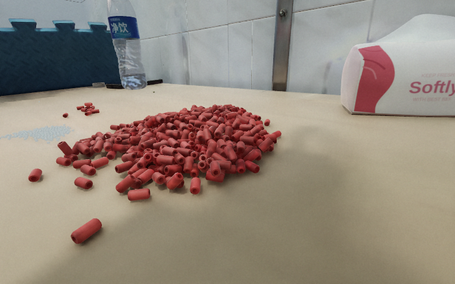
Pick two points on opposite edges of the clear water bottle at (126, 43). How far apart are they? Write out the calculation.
Actual span ≈ 6.3 cm
Edges: (114, 46), (140, 41)
Span in pixels = √((140 − 114)² + (46 − 41)²) = 26 px
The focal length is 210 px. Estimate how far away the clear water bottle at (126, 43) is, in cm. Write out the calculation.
Depth = focal length × actual span / span in pixels = 210 × 6.3 / 26 = 50.9 cm
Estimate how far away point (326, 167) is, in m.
0.140
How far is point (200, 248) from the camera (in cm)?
8.3
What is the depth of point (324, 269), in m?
0.073
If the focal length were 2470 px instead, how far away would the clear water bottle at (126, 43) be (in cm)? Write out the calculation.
Depth = focal length × actual span / span in pixels = 2470 × 6.3 / 26 = 598.5 cm
